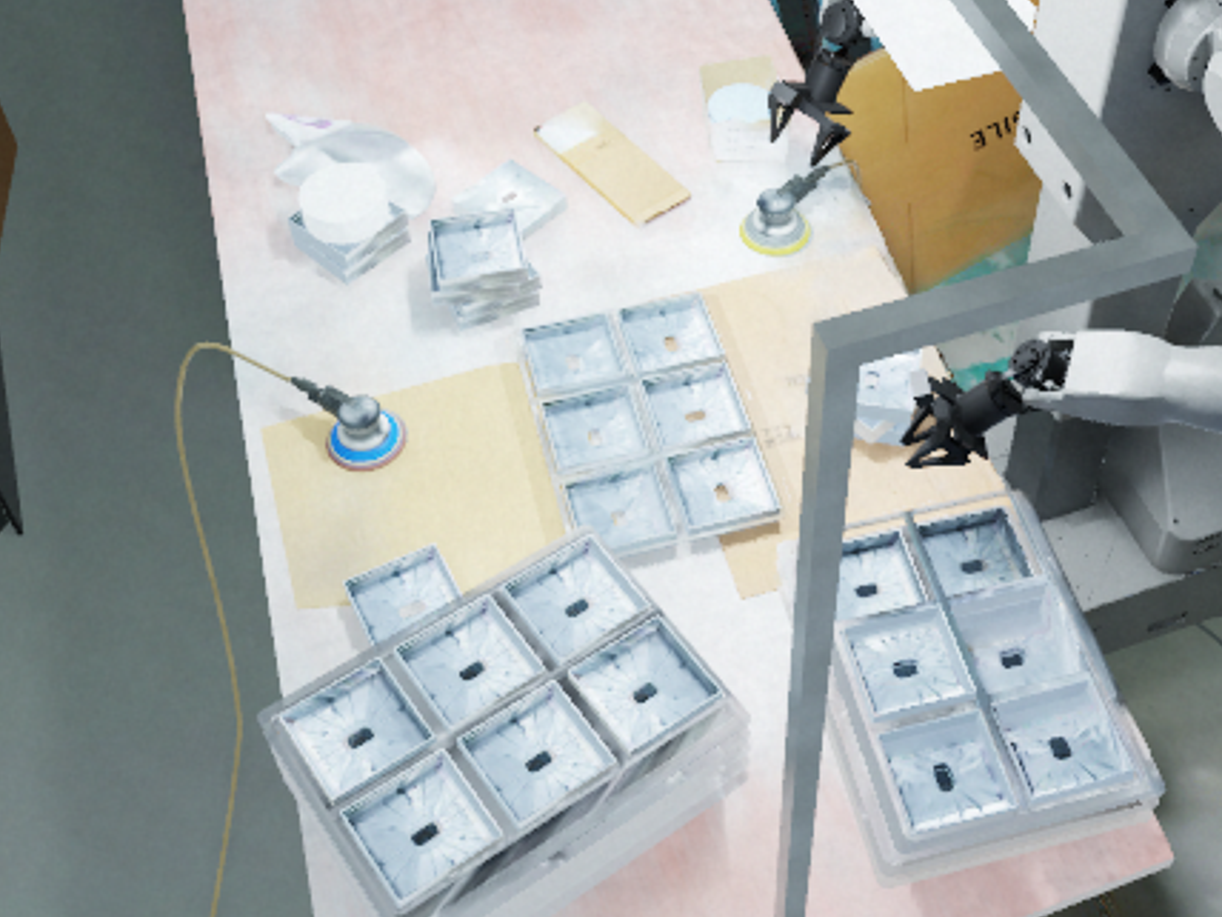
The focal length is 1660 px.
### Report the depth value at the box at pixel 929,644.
2.09 m

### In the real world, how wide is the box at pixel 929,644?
0.14 m

